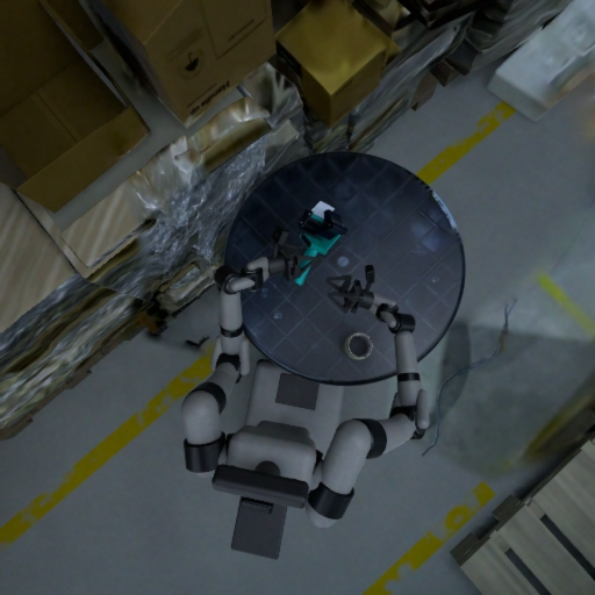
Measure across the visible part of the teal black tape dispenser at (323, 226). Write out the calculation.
Physical size ≈ 13.0 cm
Opposite edges: (301, 239), (341, 217)
Apparent size = √((341 - 301)² + (239 - 217)²) = 46 px
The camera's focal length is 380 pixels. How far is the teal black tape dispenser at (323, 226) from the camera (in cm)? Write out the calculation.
Distance = focal length × physical size / apparent size = 380 × 13.0 / 46 = 107.4 cm
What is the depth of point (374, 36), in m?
1.302
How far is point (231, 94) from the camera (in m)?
1.346
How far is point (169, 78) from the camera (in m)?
1.112
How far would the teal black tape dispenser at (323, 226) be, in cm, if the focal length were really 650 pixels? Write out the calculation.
Distance = focal length × physical size / apparent size = 650 × 13.0 / 46 = 183.7 cm
